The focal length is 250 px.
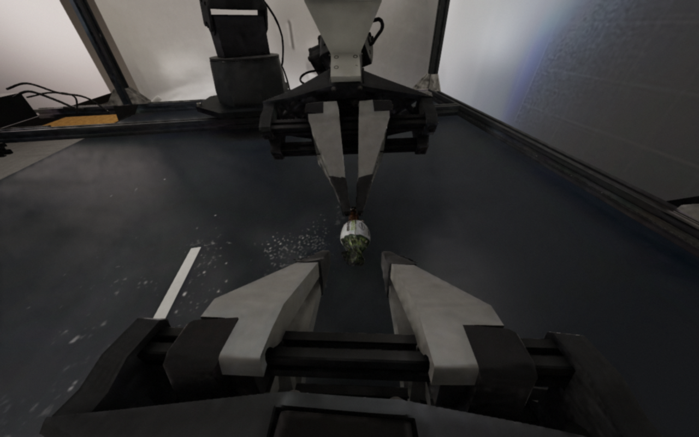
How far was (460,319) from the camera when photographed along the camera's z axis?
0.075 metres

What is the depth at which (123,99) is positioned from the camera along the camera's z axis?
58.1 centimetres

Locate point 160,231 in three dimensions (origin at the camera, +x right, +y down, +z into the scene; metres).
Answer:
(-0.187, 0.013, 0.245)

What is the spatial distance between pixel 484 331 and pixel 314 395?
5.0cm

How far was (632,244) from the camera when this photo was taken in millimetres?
214

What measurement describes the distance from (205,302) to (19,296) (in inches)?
5.75

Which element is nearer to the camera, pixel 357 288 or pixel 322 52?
pixel 357 288

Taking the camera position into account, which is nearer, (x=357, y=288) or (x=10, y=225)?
(x=357, y=288)

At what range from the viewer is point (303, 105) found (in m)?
0.221

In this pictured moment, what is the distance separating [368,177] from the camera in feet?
0.638

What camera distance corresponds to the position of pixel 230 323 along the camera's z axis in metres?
0.074

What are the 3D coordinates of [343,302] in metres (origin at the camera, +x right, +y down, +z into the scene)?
(-0.004, 0.060, 0.177)

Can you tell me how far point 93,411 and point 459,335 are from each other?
98mm

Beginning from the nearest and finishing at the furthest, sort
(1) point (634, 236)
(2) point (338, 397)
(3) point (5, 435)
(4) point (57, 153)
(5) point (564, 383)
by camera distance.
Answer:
(2) point (338, 397) < (5) point (564, 383) < (3) point (5, 435) < (1) point (634, 236) < (4) point (57, 153)

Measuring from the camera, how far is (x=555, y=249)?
212mm

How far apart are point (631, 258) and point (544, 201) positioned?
0.086m

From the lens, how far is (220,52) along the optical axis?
1.412 feet
